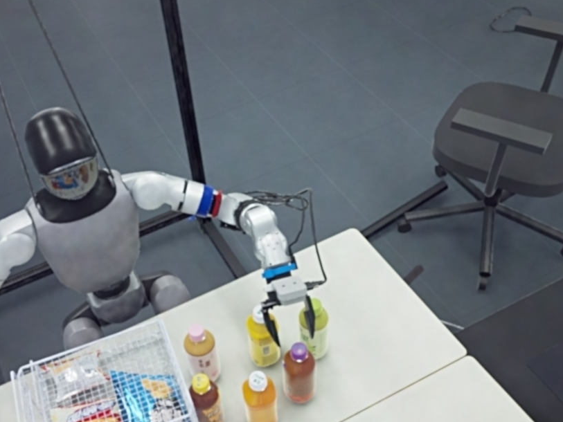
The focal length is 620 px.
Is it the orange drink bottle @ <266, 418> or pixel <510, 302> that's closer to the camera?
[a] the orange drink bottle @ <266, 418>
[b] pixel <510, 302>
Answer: a
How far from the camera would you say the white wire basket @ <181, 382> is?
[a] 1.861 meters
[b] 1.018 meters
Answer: b
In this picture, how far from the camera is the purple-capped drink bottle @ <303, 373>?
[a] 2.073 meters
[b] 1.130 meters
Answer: b
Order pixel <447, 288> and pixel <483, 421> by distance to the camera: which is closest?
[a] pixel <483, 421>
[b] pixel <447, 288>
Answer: a
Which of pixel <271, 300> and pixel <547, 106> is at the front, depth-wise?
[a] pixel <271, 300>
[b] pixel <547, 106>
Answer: a
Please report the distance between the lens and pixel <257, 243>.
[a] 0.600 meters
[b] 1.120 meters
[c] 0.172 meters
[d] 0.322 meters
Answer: b
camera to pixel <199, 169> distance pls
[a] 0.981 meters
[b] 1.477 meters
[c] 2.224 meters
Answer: c
